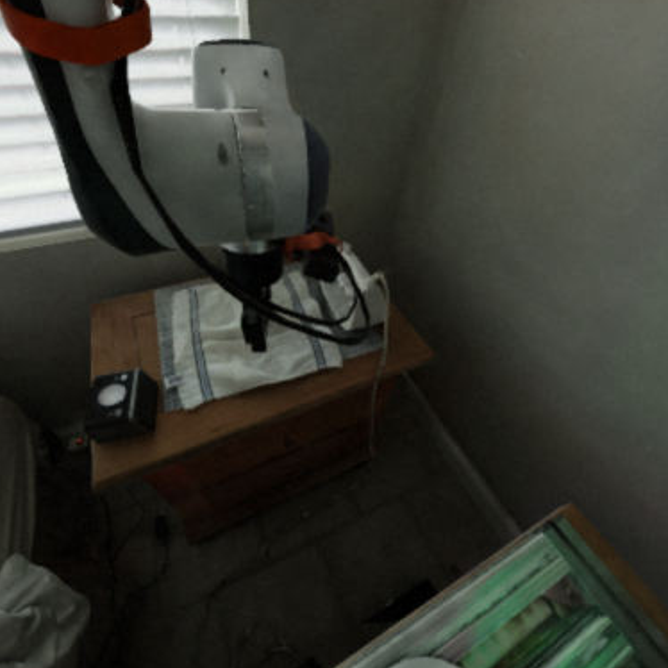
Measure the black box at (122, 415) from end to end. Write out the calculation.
Actual span ≈ 10.7 cm
Endpoints: (115, 373), (126, 439)
Span in the image = √((126 - 115)² + (439 - 373)²) = 67 px
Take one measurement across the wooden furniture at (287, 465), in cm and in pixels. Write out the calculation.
Actual span ≈ 42.4 cm
Endpoints: (207, 501), (356, 435)
Span in the image = √((356 - 207)² + (501 - 435)²) = 163 px
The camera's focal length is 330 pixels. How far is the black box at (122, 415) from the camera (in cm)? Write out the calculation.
Distance from the camera = focal length · actual span / span in the image = 330 · 10.7 / 67 = 52.7 cm
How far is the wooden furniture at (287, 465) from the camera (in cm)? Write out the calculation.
Distance from the camera = focal length · actual span / span in the image = 330 · 42.4 / 163 = 85.8 cm
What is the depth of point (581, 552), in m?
0.359
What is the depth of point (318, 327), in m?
0.727
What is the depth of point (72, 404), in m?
1.061
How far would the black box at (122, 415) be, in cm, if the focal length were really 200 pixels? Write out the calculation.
Distance from the camera = focal length · actual span / span in the image = 200 · 10.7 / 67 = 31.9 cm
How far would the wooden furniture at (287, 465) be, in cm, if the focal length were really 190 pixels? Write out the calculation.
Distance from the camera = focal length · actual span / span in the image = 190 · 42.4 / 163 = 49.4 cm
